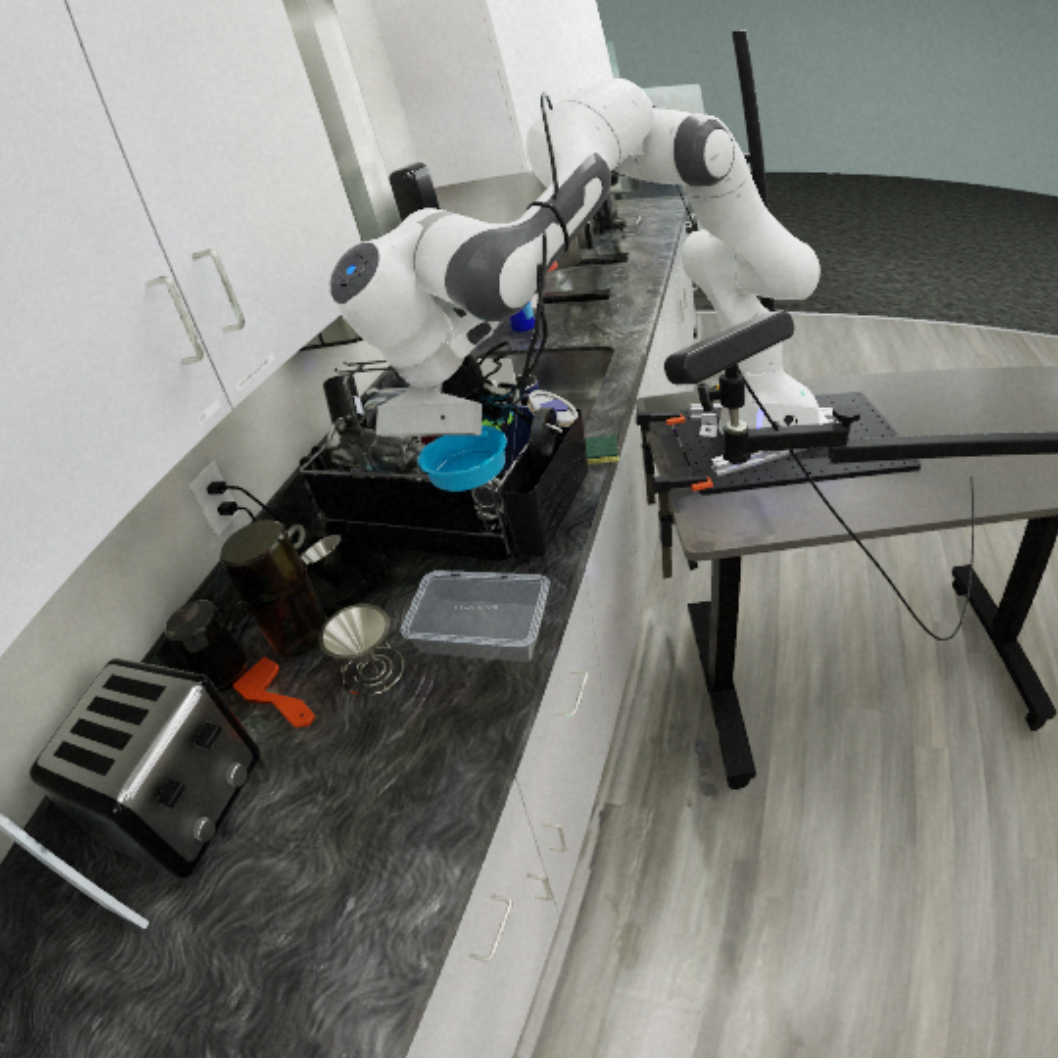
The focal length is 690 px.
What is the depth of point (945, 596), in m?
1.785
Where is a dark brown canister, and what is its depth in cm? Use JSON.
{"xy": [287, 616], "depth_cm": 106.3}
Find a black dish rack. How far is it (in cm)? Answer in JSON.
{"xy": [535, 506], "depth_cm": 104.9}
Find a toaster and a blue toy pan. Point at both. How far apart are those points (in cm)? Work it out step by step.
Toaster: pixel (142, 794), depth ≈ 75.4 cm
Blue toy pan: pixel (453, 463), depth ≈ 93.0 cm
Gap in the image plane ≈ 56.0 cm
Depth gap = 93.0 − 75.4 = 17.6 cm
Total distance = √(gap in the image plane² + depth gap²) = √(56.0² + 17.6²) = 58.7 cm
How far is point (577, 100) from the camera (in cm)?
66.1
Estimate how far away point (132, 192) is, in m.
0.575
